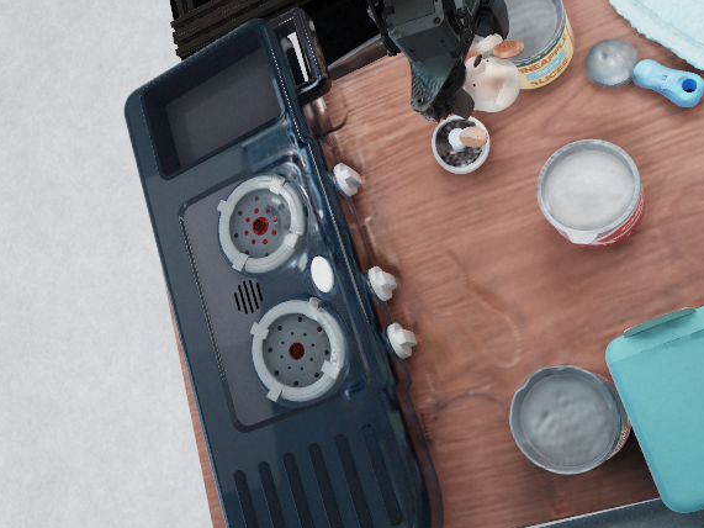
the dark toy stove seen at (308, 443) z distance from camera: 23.6 inches.
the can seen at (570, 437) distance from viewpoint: 19.5 inches.
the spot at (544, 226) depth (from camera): 23.5 inches.
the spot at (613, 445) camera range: 18.7 inches.
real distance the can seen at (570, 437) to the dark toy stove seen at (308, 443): 7.9 inches.
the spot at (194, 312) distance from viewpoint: 26.0 inches.
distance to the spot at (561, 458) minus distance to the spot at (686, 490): 3.3 inches.
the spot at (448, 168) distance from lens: 24.1 inches.
